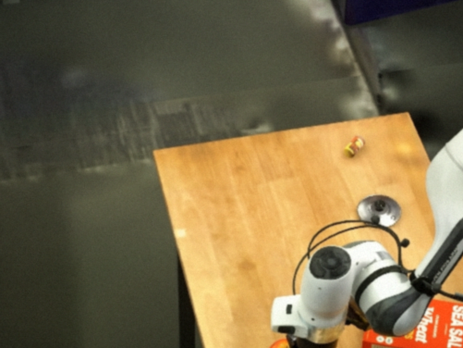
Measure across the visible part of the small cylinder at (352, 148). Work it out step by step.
Physical size: about 5.5 cm
Edges: (346, 155), (362, 137)
Apparent size = sqrt((362 - 346)^2 + (155 - 137)^2) = 24 px
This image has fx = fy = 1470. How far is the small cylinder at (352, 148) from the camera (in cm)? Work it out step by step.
Distance from the camera = focal length * physical size / apparent size = 1470 * 5.5 / 24 = 336.9 cm
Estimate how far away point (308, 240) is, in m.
3.08
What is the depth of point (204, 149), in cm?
326.0
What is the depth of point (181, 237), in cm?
307.5
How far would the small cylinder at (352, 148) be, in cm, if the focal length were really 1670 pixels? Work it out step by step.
Distance from the camera = focal length * physical size / apparent size = 1670 * 5.5 / 24 = 382.7 cm
